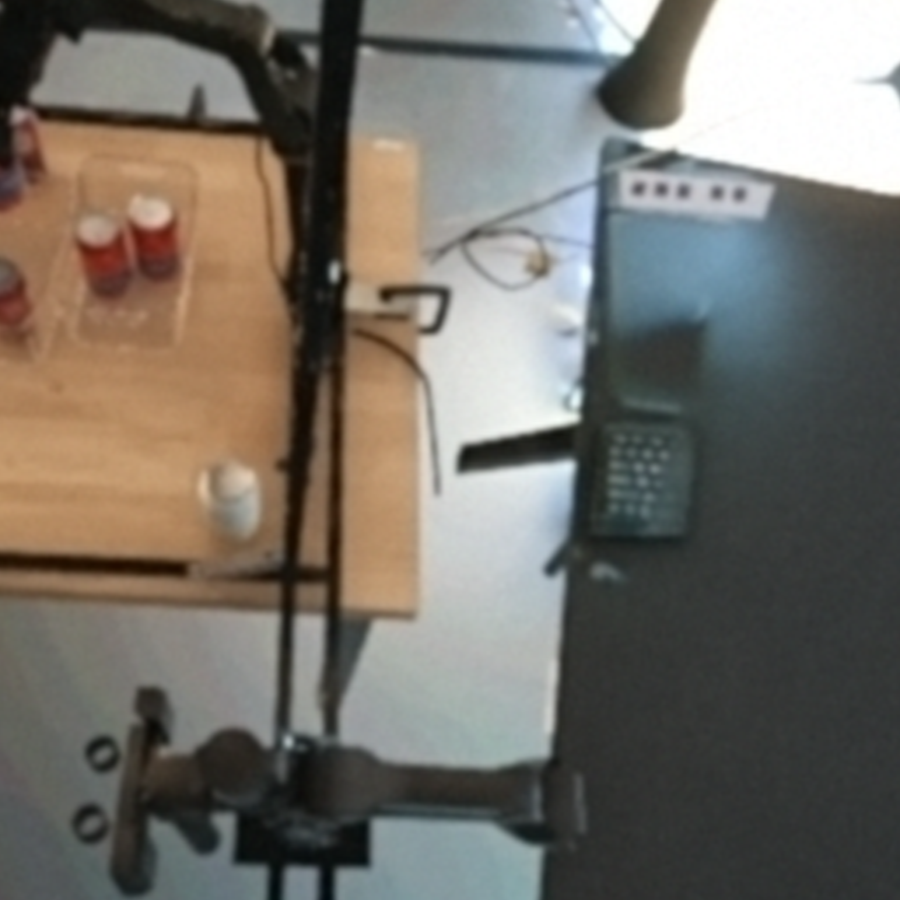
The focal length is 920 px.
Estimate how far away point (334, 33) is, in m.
0.44
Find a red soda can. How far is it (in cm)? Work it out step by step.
Location: (99, 229)
Edge pixels: (93, 210), (112, 304)
Size in the image = √((112 − 93)² + (304 − 210)²) = 96 px
Actual size ≈ 12.4 cm
Depth = focal length × actual size / size in the image = 920 × 12.4 / 96 = 118.8 cm
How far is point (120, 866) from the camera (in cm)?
77.1
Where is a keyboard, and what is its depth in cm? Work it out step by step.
Location: (656, 460)
Edge pixels: (591, 475), (689, 484)
Size in the image = √((689 − 591)² + (484 − 475)²) = 98 px
Actual size ≈ 12.6 cm
Depth = focal length × actual size / size in the image = 920 × 12.6 / 98 = 118.3 cm
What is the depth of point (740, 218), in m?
1.39
